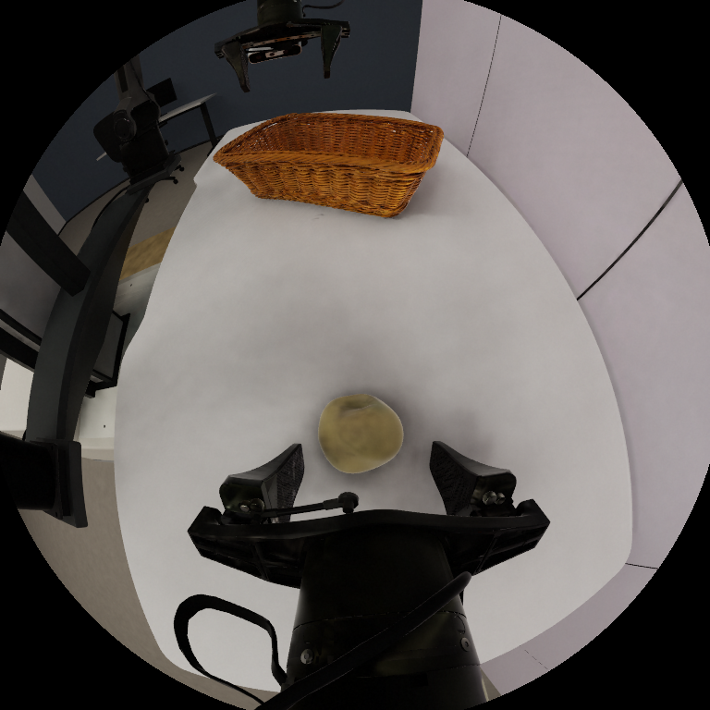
(1) Is the brown wicker basket nearer the camera than the pale yellow lumpy food, or is it the reverse?
Solution: The pale yellow lumpy food
(2) Let's figure out how wide the pale yellow lumpy food is. Measure in cm. Roughly is fine. Spell it out.
Solution: Six centimetres
